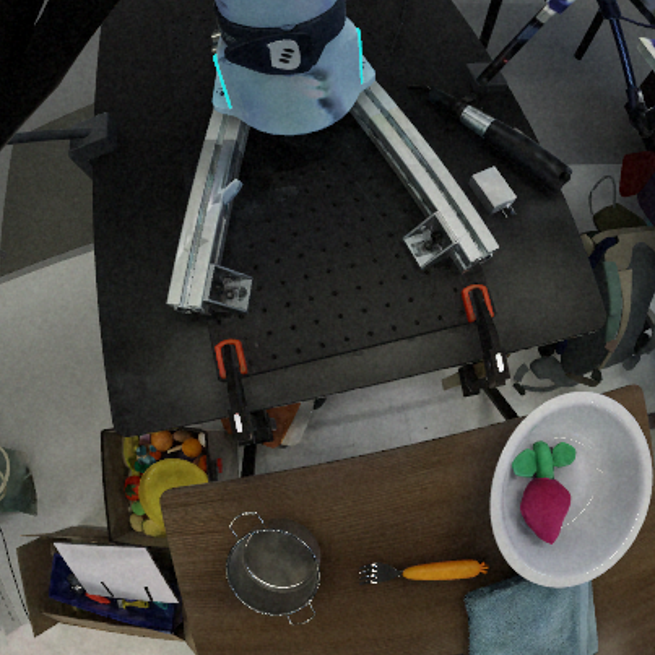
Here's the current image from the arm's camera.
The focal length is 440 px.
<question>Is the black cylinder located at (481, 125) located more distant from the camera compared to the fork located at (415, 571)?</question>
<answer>Yes</answer>
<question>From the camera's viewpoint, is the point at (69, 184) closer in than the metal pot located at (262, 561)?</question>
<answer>No</answer>
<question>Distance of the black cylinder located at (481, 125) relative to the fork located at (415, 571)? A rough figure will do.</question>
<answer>Approximately 21 inches</answer>
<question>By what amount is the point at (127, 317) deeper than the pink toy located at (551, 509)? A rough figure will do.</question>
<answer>Approximately 3 inches</answer>
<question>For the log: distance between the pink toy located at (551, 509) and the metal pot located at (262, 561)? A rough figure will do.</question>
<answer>Approximately 13 inches</answer>
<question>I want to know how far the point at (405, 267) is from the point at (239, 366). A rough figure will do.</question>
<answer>Approximately 8 inches</answer>
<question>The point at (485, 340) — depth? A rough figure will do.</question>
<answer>Approximately 17 inches</answer>
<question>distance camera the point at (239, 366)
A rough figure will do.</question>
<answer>Approximately 17 inches</answer>
